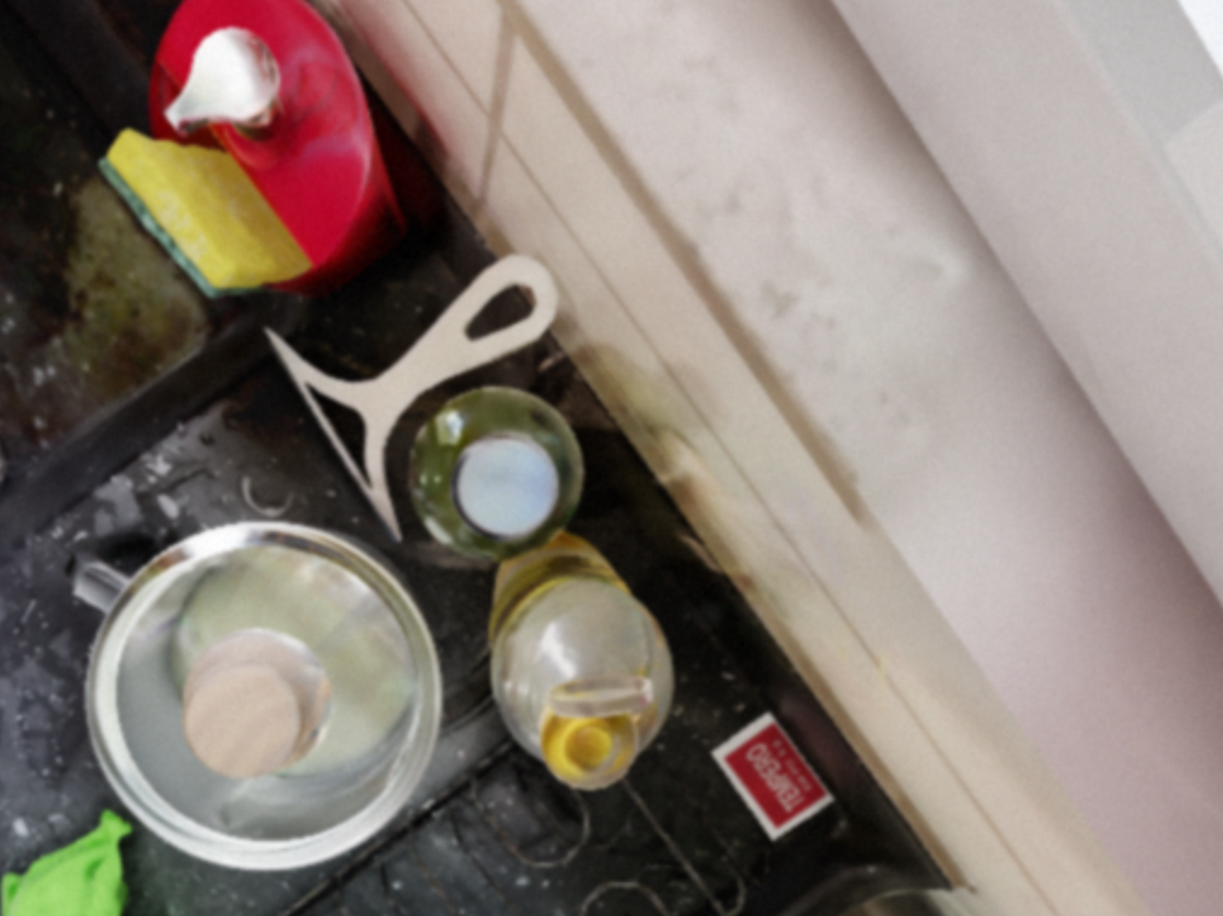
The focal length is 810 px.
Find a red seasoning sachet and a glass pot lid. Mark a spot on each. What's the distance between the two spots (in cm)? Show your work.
Red seasoning sachet: at (789, 803), depth ~ 55.7 cm
Glass pot lid: at (211, 738), depth ~ 36.2 cm
Difference across the image ~ 33.8 cm
Depth difference = 55.7 - 36.2 = 19.5 cm
Total distance = sqrt(difference across the image**2 + depth difference**2) = sqrt(33.8**2 + 19.5**2) = 39.0 cm
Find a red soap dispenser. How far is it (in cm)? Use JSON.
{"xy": [254, 102], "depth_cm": 31.1}
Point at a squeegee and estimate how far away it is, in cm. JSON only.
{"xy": [419, 366], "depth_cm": 43.0}
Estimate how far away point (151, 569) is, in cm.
39.8
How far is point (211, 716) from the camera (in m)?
0.361
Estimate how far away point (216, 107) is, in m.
0.311
